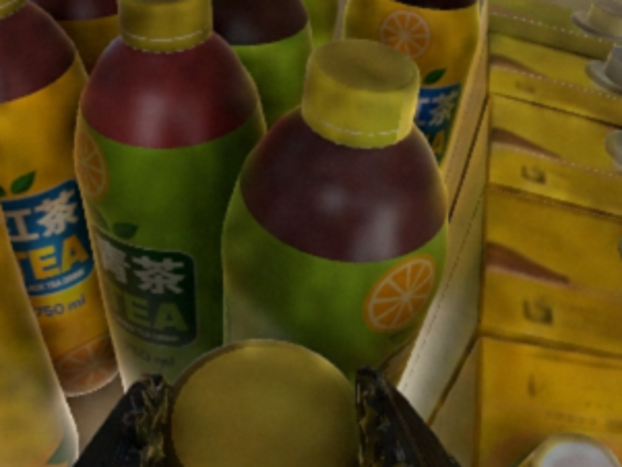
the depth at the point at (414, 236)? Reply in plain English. The point at (414, 236) has a depth from the camera of 6.9 inches.
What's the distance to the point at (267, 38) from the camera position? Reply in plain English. The range from the camera to the point at (267, 38) is 9.9 inches.
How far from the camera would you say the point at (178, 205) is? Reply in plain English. The point at (178, 205) appears at a camera distance of 8.2 inches.
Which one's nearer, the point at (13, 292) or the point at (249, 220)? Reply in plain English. Depth-wise, of the point at (13, 292) and the point at (249, 220), the nearer is the point at (249, 220).
